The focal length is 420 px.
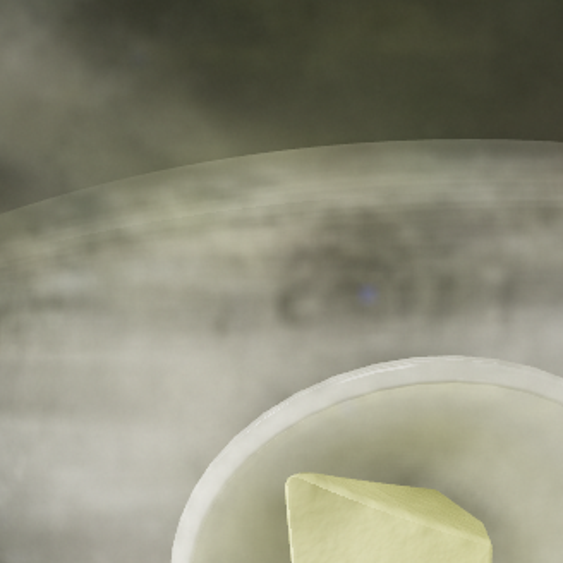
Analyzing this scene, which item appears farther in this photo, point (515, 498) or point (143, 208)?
point (143, 208)

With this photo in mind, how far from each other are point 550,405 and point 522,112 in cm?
7.3

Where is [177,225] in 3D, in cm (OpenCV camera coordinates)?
(-3.6, -1.9, 14.1)

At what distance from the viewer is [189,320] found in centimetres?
14.2

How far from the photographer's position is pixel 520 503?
9.3cm

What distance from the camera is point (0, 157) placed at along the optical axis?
0.106m

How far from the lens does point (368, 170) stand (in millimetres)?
120

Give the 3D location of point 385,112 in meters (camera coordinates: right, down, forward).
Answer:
(0.024, -0.042, 0.097)

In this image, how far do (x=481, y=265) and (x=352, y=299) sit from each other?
43mm

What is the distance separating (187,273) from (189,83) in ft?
0.231

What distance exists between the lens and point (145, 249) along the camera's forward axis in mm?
146

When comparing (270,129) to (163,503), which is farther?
(163,503)

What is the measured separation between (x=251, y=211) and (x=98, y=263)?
0.209 feet

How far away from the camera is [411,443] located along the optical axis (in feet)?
0.337

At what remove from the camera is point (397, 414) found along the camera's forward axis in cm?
9.3

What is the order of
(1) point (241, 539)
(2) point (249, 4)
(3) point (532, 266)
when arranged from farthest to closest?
(3) point (532, 266)
(1) point (241, 539)
(2) point (249, 4)

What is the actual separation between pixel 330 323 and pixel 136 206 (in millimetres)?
76

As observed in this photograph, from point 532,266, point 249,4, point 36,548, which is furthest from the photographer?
point 36,548

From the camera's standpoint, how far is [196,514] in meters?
0.074

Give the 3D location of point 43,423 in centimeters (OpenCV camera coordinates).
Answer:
(-10.1, 5.3, 15.0)

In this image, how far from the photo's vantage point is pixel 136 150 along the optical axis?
11.2cm

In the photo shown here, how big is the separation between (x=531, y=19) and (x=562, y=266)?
86 millimetres

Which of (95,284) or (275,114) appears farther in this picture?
(95,284)
